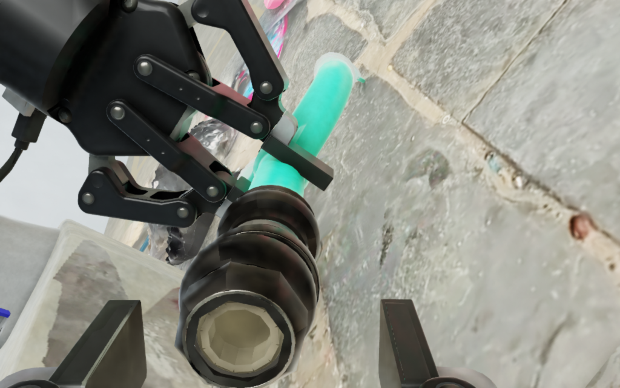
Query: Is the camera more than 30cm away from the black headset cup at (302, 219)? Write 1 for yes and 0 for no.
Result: 0
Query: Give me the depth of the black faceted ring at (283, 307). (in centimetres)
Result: 14.3cm, roughly.
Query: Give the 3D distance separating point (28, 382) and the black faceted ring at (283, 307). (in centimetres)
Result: The distance is about 5.9cm.
